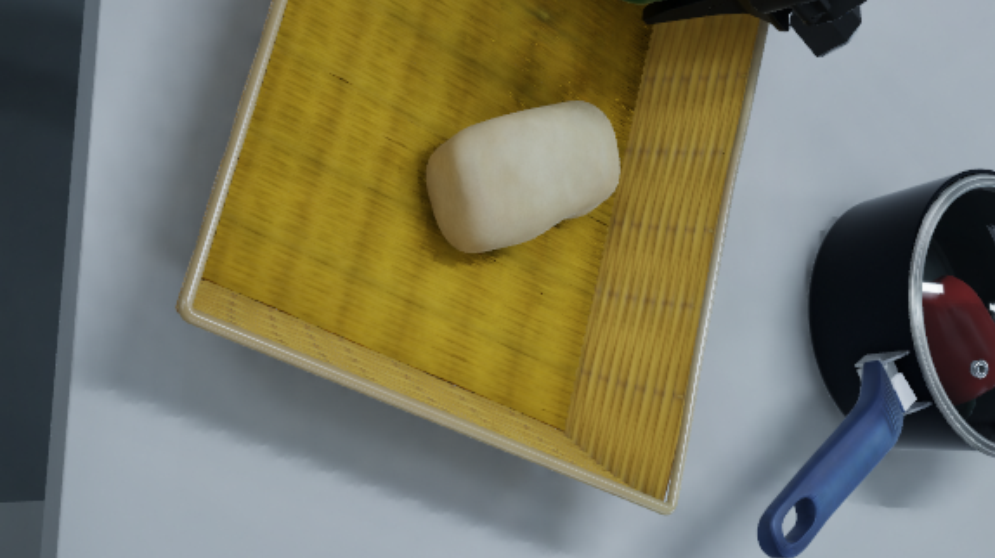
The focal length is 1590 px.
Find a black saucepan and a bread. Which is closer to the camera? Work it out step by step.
Black saucepan: pixel (876, 312), depth ~ 91.3 cm
Bread: pixel (522, 194), depth ~ 77.8 cm
Comparison: 77.8 < 91.3
Closer to the camera: bread
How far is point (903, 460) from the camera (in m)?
1.006
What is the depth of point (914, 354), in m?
0.894
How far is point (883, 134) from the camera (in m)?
1.037
